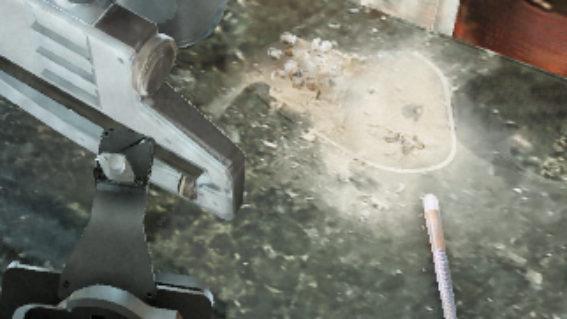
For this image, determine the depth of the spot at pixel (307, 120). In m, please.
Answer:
1.175
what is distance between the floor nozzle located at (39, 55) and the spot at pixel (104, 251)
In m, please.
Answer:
0.226
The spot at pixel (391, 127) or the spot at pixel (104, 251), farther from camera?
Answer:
spot at pixel (391, 127)
